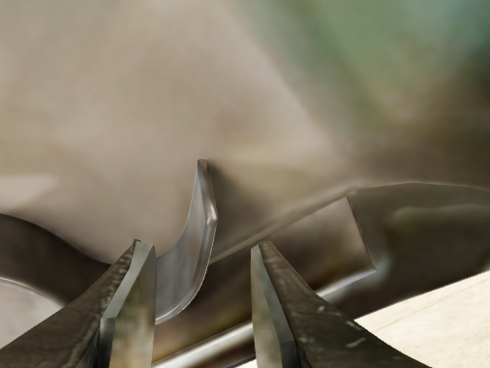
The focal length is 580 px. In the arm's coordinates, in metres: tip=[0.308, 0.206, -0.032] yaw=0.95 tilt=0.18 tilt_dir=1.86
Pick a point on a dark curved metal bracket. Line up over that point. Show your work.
Dark curved metal bracket: at (68, 267)
Spot straight below the gripper: (190, 177)
Gap right in the image ≈ -0.036 m
Gap up in the image ≈ -0.021 m
Image right, in the arm's axes = (cos(yaw), sin(yaw)) = (cos(0.95), sin(0.95)) = (0.582, 0.813)
Image up, in the arm's axes = (-sin(yaw), cos(yaw)) = (-0.813, 0.582)
Move = gap right × image right + gap up × image up = -0.036 × (0.582, 0.813) + (-0.021) × (-0.813, 0.582) = (-0.004, -0.041) m
Goal = tip + move = (0.308, 0.206) + (-0.004, -0.041) = (0.304, 0.165) m
Distance to move = √((-0.004)² + (-0.041)²) = 0.041 m
Already lined up (within 0.02 m)? 0.041 ≥ 0.02, so no
